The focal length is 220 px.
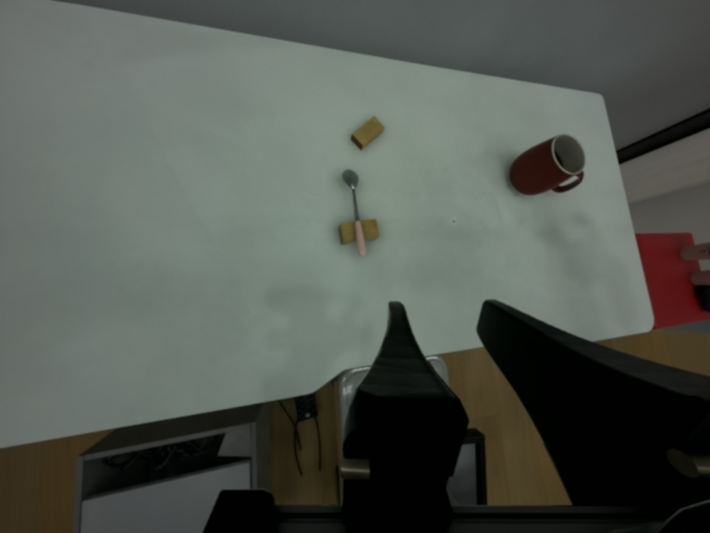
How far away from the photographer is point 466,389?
3.968 feet

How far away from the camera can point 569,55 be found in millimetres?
463

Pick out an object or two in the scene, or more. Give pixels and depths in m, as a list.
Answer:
- spoon (353, 179): 0.337 m
- red cup (562, 153): 0.415 m
- wooden block (375, 130): 0.380 m

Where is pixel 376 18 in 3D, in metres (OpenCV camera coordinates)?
(0.037, -0.418, 0.367)

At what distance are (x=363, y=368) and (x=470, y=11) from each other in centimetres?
86.5

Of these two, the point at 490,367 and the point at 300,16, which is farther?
the point at 490,367

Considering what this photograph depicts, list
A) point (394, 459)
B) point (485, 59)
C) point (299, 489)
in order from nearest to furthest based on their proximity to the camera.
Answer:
point (394, 459) < point (485, 59) < point (299, 489)

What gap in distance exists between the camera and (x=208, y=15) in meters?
0.34

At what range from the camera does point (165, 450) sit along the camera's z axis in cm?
70.0

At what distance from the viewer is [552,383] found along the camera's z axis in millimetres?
74

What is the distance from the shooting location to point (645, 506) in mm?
47

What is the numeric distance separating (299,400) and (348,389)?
0.40m

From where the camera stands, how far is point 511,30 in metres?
0.40

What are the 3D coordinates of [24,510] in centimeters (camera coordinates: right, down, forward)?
(-116.8, 86.1, 77.0)

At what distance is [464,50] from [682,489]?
0.63 metres

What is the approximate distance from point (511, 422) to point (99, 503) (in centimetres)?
175.1

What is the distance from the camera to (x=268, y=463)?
35.76 inches

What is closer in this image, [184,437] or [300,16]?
[300,16]
